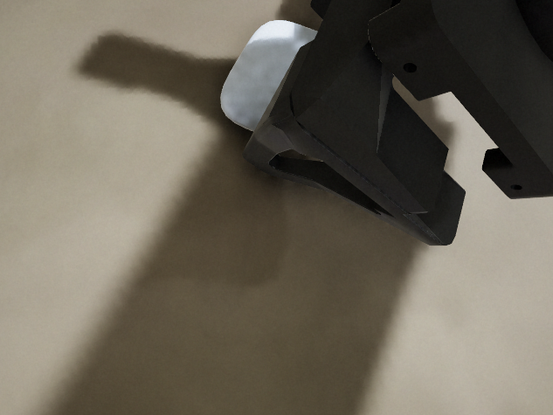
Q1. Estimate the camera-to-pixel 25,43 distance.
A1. 183 mm

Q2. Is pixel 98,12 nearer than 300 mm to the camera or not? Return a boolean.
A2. True

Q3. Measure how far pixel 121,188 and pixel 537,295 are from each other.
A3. 174 mm

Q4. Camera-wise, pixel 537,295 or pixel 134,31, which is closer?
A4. Pixel 537,295

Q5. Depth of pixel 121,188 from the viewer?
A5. 156 mm

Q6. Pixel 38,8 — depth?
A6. 193 mm

